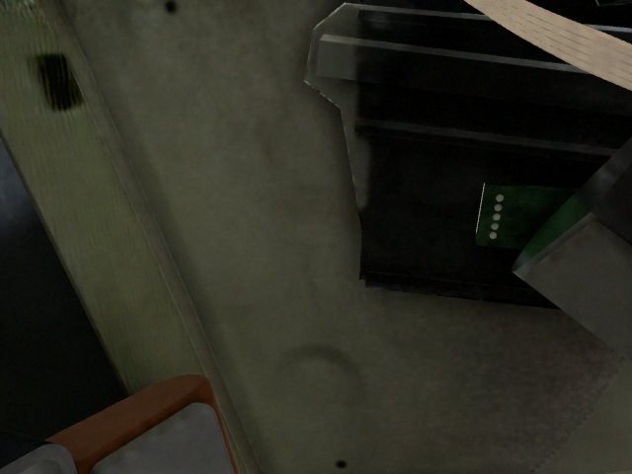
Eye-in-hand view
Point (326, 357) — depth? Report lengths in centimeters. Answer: roughly 16.5 cm
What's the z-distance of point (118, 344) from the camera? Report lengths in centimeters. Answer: roughly 13.3 cm
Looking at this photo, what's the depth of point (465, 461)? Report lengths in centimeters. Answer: roughly 17.0 cm
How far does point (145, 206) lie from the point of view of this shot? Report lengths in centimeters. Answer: roughly 15.6 cm
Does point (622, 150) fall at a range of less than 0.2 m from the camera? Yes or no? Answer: yes
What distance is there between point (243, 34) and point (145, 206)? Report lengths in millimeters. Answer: roughly 49 mm
